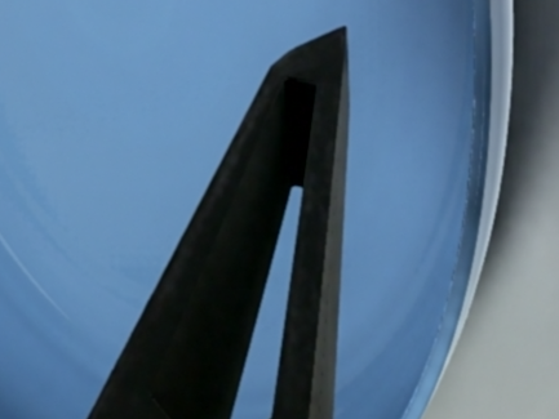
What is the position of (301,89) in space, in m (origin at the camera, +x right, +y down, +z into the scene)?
(0.002, -0.011, 0.114)

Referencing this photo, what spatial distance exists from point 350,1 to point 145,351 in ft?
0.316

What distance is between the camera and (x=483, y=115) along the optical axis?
12.5 centimetres

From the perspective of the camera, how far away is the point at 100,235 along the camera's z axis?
0.235 m

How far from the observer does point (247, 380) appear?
0.690ft

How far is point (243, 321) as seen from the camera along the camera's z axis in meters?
0.107

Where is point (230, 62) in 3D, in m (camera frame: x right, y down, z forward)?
(-0.008, -0.023, 0.194)

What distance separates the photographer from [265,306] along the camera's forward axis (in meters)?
0.204

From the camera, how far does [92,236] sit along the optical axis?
0.237 meters

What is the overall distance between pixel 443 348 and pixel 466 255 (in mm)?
13

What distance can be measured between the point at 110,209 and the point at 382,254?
69mm

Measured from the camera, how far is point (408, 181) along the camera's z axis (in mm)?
171

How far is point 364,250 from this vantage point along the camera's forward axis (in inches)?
7.17

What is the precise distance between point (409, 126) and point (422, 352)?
3.0 centimetres

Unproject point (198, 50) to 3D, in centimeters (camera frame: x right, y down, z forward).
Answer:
(-1.3, -2.5, 19.9)

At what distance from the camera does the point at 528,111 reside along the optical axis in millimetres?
158
